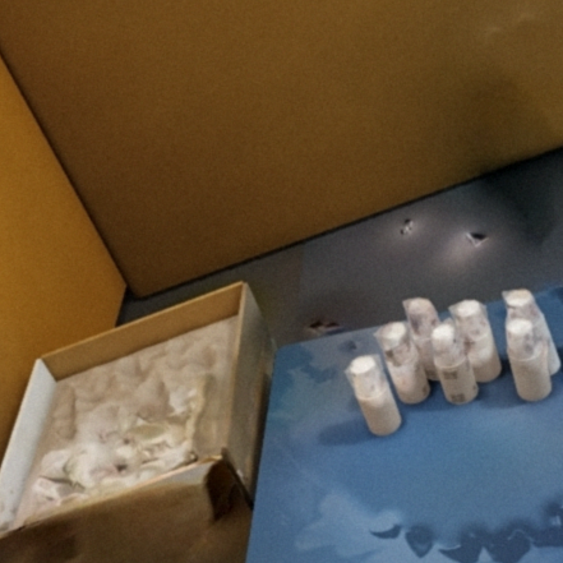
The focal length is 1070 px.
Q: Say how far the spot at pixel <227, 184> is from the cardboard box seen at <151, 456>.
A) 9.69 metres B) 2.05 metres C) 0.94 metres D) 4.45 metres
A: C) 0.94 metres
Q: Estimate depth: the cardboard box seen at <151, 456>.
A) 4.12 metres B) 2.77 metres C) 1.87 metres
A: C) 1.87 metres
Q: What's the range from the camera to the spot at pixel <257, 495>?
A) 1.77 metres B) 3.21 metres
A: A) 1.77 metres
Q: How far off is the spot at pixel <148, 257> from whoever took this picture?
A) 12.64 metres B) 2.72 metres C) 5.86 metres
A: B) 2.72 metres
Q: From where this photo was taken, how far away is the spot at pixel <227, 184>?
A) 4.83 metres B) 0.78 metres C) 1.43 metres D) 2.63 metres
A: D) 2.63 metres
